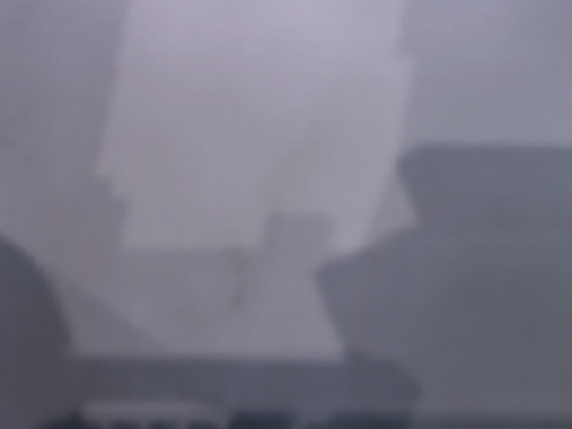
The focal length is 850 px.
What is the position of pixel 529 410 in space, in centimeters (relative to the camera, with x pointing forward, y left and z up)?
(7.3, -2.1, -1.7)

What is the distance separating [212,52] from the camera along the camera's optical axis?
7.8cm

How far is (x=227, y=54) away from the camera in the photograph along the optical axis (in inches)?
3.07

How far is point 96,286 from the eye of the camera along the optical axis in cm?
7.4

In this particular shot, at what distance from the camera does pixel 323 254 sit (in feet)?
0.245

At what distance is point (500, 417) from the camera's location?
0.237ft

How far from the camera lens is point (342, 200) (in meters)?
0.076

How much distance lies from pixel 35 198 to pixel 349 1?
34 millimetres

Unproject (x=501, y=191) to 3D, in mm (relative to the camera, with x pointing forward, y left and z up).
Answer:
(76, -19, 2)

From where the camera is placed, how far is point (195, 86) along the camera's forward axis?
0.077m

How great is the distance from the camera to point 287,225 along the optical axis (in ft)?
0.247

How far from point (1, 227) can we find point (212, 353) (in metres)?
0.022

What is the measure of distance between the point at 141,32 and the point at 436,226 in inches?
1.27

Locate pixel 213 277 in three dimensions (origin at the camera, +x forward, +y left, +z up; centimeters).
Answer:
(7.4, 0.6, -0.5)

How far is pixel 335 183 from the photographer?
0.076 meters

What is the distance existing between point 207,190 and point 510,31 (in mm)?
32

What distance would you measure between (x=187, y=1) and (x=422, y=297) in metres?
0.035

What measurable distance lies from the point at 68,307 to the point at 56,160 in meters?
0.013
